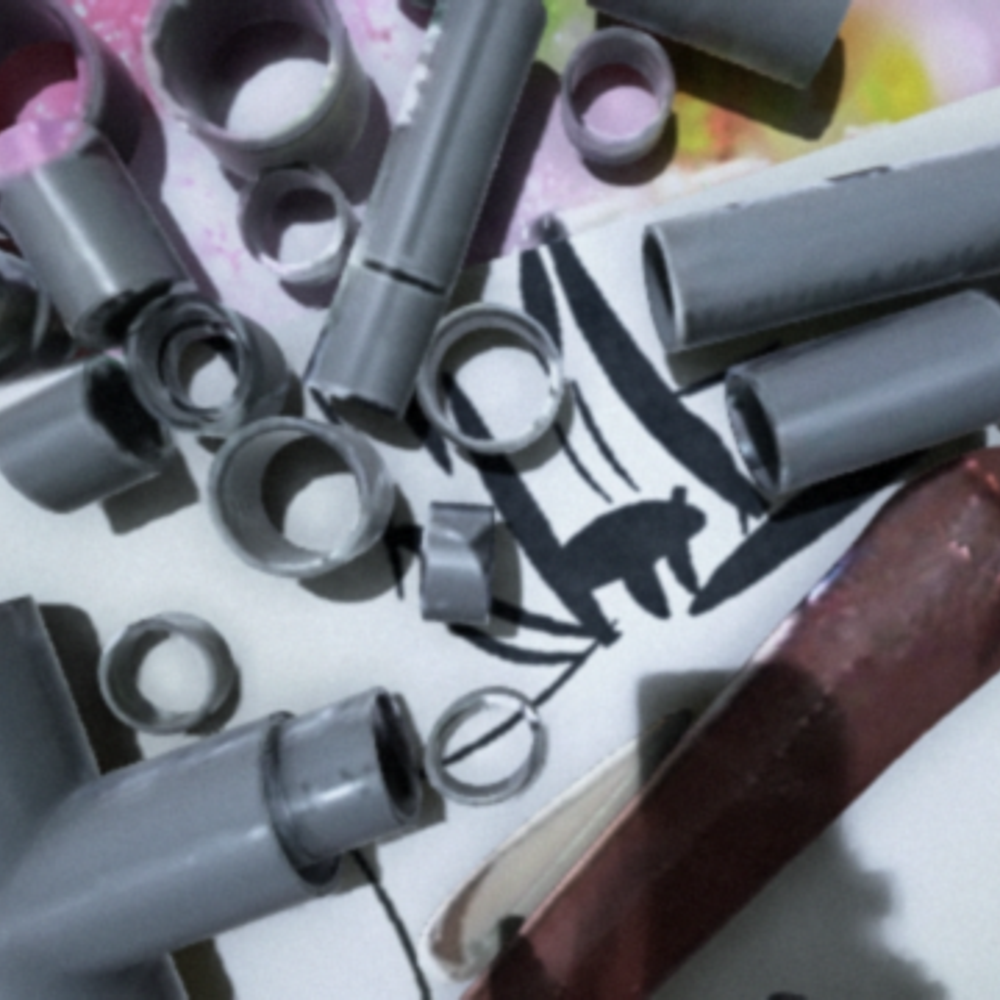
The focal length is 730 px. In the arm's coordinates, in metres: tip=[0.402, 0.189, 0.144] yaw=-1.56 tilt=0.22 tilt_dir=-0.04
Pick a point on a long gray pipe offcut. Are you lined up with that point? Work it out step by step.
Long gray pipe offcut: pixel (462, 43)
Spot straight below the gripper: (553, 786)
Error right in the image ≈ -0.010 m
Error up in the image ≈ 0.142 m
Image right, in the arm's axes = (cos(yaw), sin(yaw)) = (cos(-1.56), sin(-1.56)) = (0.011, -1.000)
Image up, in the arm's axes = (-sin(yaw), cos(yaw)) = (1.000, 0.011)
Move = error right · image right + error up · image up = -0.010 · (0.011, -1.000) + 0.142 · (1.000, 0.011) = (0.142, 0.012) m
New position = tip + move = (0.402, 0.189) + (0.142, 0.012) = (0.544, 0.201) m
Length of the move = √(0.142² + 0.012²) = 0.143 m
Lined up (within 0.02 m)? 0.143 ≥ 0.02, so no
